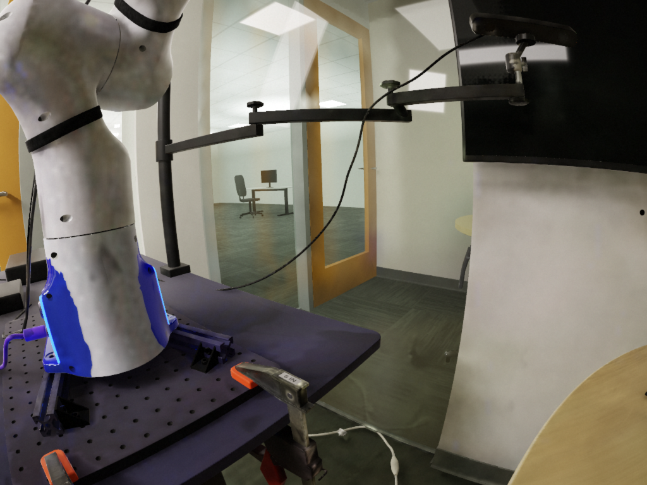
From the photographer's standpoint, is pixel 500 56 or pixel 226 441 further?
pixel 500 56

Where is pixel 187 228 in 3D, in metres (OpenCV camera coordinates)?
(-0.710, -0.071, 1.552)

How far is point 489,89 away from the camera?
393 millimetres

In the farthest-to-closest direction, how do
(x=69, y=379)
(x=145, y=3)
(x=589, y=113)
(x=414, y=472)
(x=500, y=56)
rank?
1. (x=414, y=472)
2. (x=500, y=56)
3. (x=589, y=113)
4. (x=69, y=379)
5. (x=145, y=3)

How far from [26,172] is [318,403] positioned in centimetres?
157.4

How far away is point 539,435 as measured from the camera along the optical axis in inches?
8.44

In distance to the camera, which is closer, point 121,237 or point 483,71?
point 121,237

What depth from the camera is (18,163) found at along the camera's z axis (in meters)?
0.803

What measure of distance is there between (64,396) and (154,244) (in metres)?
1.327

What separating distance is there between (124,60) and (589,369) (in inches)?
41.24

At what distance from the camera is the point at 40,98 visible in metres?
0.176

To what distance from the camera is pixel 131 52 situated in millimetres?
247

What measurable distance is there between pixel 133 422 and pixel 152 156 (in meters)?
1.425

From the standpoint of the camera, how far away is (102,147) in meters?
0.239

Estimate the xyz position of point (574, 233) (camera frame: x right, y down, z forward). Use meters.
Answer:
(0.559, -0.019, 0.553)

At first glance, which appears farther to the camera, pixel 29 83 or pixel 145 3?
pixel 145 3

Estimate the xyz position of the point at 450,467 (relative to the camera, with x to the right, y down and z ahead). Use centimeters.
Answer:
(43.4, 77.0, 83.8)

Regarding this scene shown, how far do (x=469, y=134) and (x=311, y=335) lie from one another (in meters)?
0.509

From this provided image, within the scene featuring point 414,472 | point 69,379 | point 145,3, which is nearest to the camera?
point 145,3

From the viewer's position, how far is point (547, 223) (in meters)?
0.593

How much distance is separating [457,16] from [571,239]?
1.837 ft

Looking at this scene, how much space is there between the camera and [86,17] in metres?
0.181

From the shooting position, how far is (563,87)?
442 millimetres
